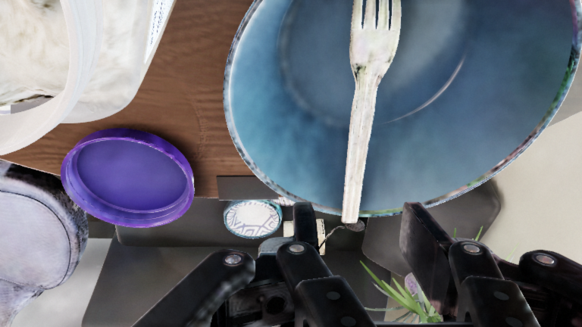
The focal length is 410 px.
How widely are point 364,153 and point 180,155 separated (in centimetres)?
13.6

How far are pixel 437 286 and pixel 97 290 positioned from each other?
1.41 meters

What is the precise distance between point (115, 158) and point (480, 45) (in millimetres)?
259

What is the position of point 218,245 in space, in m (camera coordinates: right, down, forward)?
(-0.259, 0.295, 1.473)

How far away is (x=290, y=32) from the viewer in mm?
243

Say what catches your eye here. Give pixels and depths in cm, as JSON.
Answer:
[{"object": "green plant", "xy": [412, 304], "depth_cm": 113.9}, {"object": "purple jar lid", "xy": [140, 184], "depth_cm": 32.3}, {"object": "patterned bowl", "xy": [259, 216], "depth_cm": 137.0}, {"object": "beige fork", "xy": [366, 48], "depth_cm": 22.0}]

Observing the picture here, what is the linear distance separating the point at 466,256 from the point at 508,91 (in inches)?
6.21

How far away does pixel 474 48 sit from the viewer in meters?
0.25

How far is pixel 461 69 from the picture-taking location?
263mm

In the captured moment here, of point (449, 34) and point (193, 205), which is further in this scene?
point (193, 205)

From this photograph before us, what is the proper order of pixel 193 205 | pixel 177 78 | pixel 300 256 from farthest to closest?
pixel 193 205
pixel 177 78
pixel 300 256

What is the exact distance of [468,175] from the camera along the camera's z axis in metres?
0.25

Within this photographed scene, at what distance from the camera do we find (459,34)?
0.25m

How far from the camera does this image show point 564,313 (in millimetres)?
119

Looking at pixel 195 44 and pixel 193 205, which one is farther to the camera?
pixel 193 205

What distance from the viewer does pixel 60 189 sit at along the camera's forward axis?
1290mm

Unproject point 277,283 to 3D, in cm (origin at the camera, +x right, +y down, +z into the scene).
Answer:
(-0.4, 3.3, 11.4)

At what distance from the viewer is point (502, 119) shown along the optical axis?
9.54 inches
